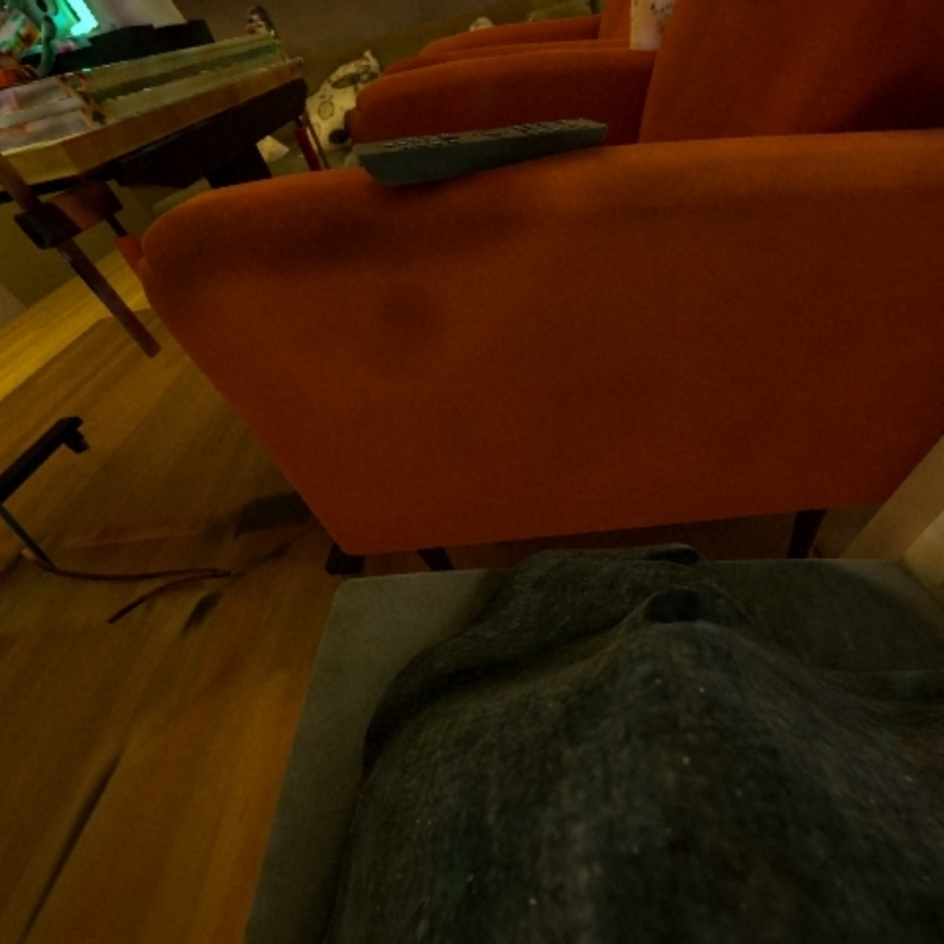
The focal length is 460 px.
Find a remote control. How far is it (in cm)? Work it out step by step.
Pixel: (384, 164)
Opposite edges: (362, 166), (607, 133)
Span in pixels = sqrt((607 - 362)**2 + (166 - 133)**2) = 247 px
Physical span ~ 17.3 cm
Distance = focal length * physical span / span in pixels = 460 * 17.3 / 247 = 32.2 cm
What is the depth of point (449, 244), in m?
0.339
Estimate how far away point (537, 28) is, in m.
1.254
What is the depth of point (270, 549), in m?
1.063
